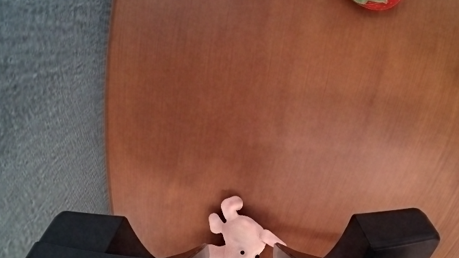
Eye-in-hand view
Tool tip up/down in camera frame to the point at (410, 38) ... Up.
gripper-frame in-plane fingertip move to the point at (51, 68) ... 4.1 inches to the left / 4.5 inches up.
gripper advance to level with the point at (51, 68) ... 0.7 inches.
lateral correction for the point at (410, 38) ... Right.
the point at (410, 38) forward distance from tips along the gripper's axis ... 1.8 inches.
